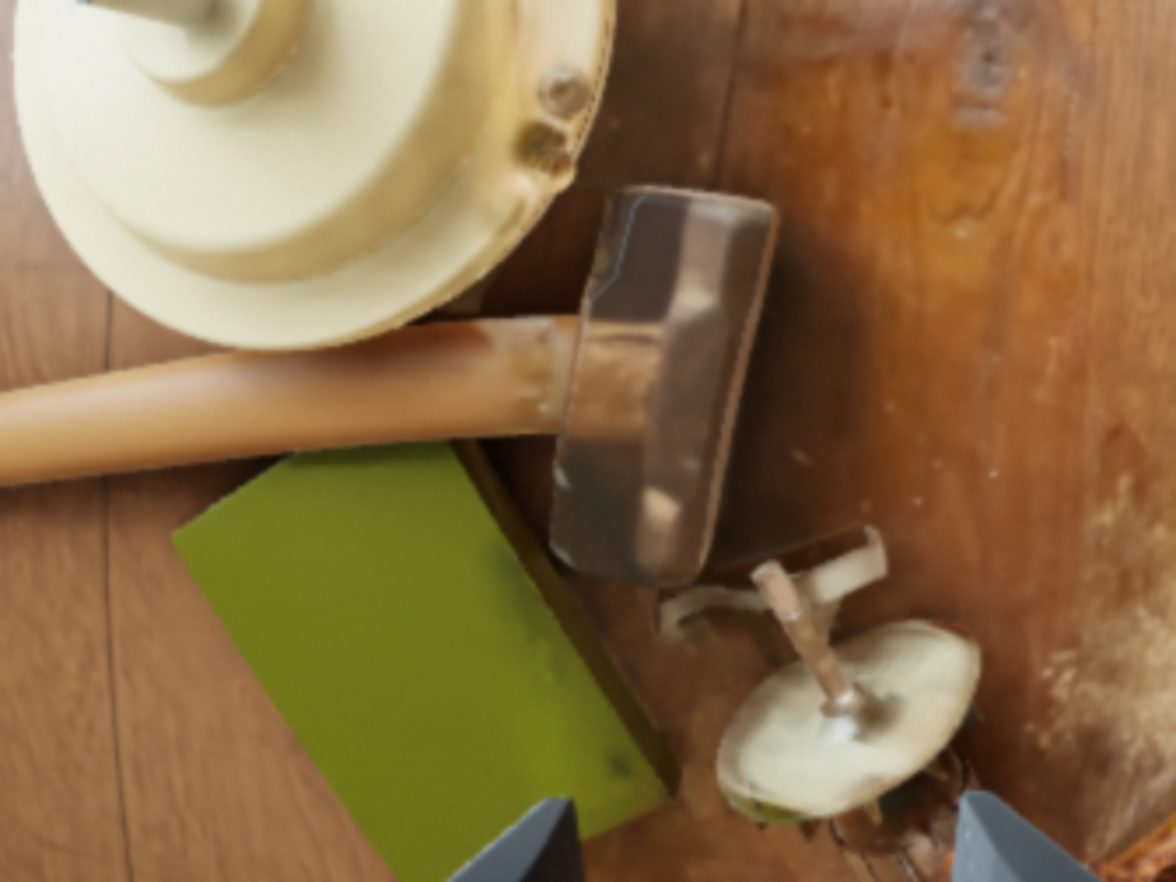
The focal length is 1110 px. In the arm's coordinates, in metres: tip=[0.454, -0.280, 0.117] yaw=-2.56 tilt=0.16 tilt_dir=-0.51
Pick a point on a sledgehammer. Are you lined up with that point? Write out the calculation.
Sledgehammer: pixel (666, 372)
Spot straight below the gripper: (815, 425)
Offset right in the picture: about -0.034 m
Offset up in the picture: about 0.023 m
Picture right, in the arm's axes = (cos(yaw), sin(yaw)) = (cos(-2.56), sin(-2.56)) = (-0.836, -0.549)
Picture up, in the arm's axes = (-sin(yaw), cos(yaw)) = (0.549, -0.836)
Move = offset right * picture right + offset up * picture up = -0.034 * (-0.836, -0.549) + 0.023 * (0.549, -0.836) = (0.041, -0.001) m
Goal = tip + move = (0.454, -0.280) + (0.041, -0.001) = (0.495, -0.281) m
Length of the move = sqrt(0.041^2 + (-0.001)^2) = 0.041 m
Lined up (within 0.02 m)? 0.041 >= 0.02, so no
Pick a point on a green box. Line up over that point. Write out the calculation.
Green box: pixel (432, 729)
Spot straight below the gripper: (815, 425)
Offset right in the picture: about -0.117 m
Offset up in the picture: about -0.093 m
Picture right, in the arm's axes = (cos(yaw), sin(yaw)) = (cos(-2.56), sin(-2.56)) = (-0.836, -0.549)
Picture up, in the arm's axes = (-sin(yaw), cos(yaw)) = (0.549, -0.836)
Move = offset right * picture right + offset up * picture up = -0.117 * (-0.836, -0.549) + (-0.093) * (0.549, -0.836) = (0.047, 0.142) m
Goal = tip + move = (0.454, -0.280) + (0.047, 0.142) = (0.501, -0.138) m
Length of the move = sqrt(0.047^2 + 0.142^2) = 0.150 m
Already lined up (within 0.02 m)? 0.150 >= 0.02, so no
